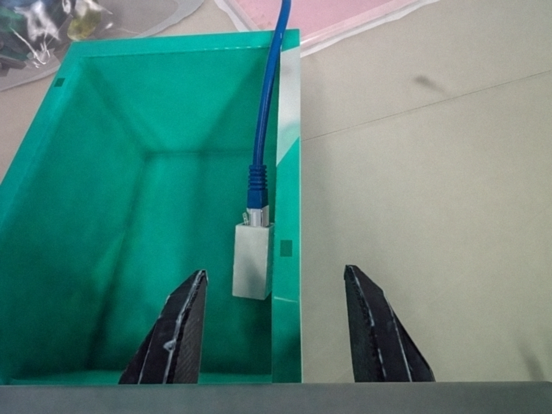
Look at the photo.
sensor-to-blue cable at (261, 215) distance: 17 centimeters
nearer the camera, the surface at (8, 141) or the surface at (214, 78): the surface at (214, 78)
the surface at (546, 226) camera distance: 20 centimeters
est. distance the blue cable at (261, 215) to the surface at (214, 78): 8 centimeters
